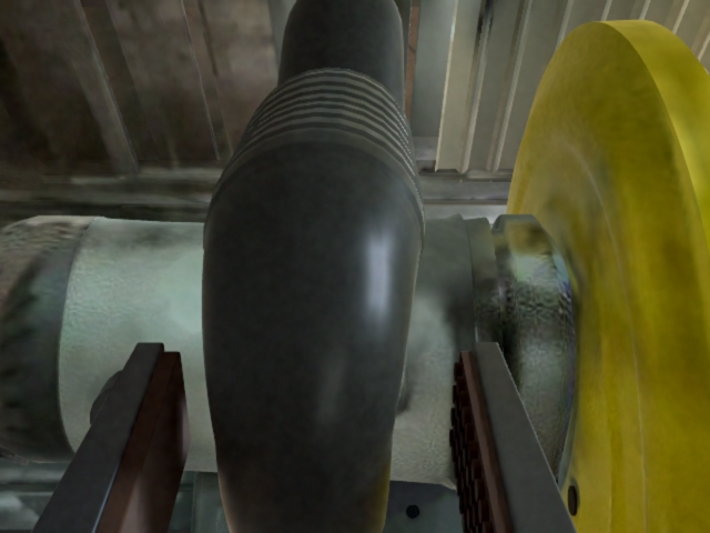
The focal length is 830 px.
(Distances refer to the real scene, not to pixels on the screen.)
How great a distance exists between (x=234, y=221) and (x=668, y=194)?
0.146 metres

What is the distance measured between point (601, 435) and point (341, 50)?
14.4 cm

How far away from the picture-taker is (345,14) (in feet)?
0.817

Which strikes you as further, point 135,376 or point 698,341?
point 698,341

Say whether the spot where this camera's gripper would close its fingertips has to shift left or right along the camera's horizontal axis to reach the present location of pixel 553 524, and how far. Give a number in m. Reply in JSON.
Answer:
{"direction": "right", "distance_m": 0.031}

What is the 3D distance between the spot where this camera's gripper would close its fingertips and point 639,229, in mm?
128

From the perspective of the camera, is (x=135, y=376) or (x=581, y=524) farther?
(x=581, y=524)

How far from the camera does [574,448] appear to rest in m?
0.296

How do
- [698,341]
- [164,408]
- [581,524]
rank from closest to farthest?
[164,408] < [698,341] < [581,524]

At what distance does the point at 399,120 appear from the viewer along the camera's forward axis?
17.5cm

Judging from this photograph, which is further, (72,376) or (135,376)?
(72,376)

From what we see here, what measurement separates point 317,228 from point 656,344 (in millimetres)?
136

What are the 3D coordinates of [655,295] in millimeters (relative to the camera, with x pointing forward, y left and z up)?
(223, -81, -8)

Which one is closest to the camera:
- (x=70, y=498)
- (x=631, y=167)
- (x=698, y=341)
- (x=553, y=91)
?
(x=70, y=498)

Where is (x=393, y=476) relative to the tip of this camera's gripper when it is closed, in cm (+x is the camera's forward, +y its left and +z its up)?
(17.9, -2.1, -6.1)

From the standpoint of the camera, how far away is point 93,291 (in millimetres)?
310

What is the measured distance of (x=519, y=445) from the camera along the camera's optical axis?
0.386ft

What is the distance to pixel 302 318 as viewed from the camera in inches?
4.39

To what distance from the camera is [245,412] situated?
11.4 cm

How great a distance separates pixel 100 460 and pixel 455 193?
1671 mm

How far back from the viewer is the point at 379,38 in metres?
0.248

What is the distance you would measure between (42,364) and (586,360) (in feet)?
0.640

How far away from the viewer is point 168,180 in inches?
70.43

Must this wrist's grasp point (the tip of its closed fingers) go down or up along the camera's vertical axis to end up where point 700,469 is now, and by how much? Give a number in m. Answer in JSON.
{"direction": "down", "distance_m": 0.027}

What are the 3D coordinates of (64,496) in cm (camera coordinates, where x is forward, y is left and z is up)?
(10.9, 3.8, -3.0)

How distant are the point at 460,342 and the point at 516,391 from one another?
16.9cm

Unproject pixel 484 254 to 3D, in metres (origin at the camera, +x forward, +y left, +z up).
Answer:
(0.312, -0.049, 0.004)
